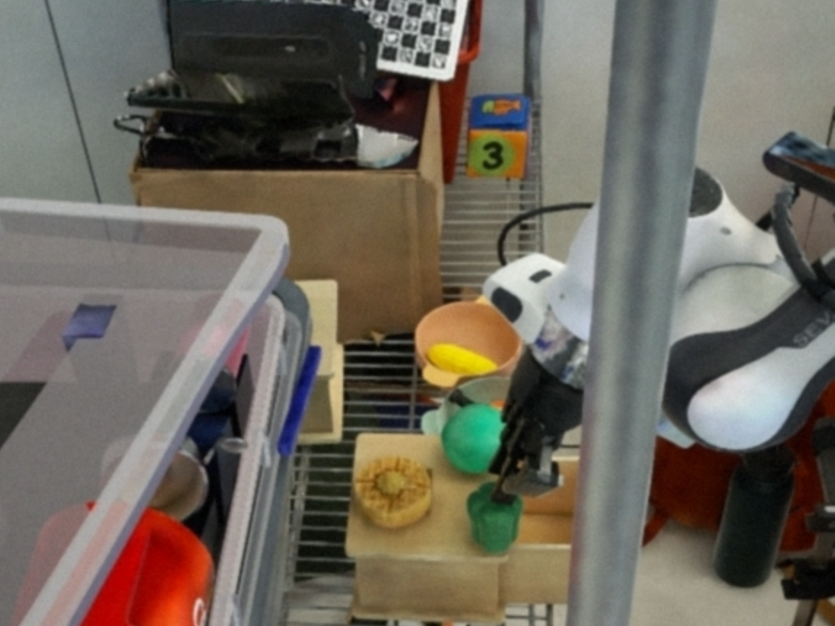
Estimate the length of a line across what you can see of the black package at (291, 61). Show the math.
Real span ≈ 23.6 cm
Opposite edges: (170, 55), (376, 66)
Span in pixels = √((376 − 170)² + (66 − 55)²) = 206 px
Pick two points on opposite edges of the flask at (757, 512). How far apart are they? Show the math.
Real span ≈ 9.0 cm
Opposite edges: (725, 505), (786, 520)
Span in pixels = √((786 − 725)² + (520 − 505)²) = 63 px
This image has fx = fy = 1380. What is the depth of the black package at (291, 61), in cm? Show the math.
Depth = focal length × real span / span in pixels = 1380 × 23.6 / 206 = 158.1 cm
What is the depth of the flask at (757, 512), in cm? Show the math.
Depth = focal length × real span / span in pixels = 1380 × 9.0 / 63 = 197.1 cm
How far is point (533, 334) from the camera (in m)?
1.069
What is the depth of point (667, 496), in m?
2.214
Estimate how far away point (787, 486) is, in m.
2.023
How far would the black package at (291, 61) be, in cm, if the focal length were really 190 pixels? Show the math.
Depth = focal length × real span / span in pixels = 190 × 23.6 / 206 = 21.8 cm
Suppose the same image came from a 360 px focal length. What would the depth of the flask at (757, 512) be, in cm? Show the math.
Depth = focal length × real span / span in pixels = 360 × 9.0 / 63 = 51.4 cm
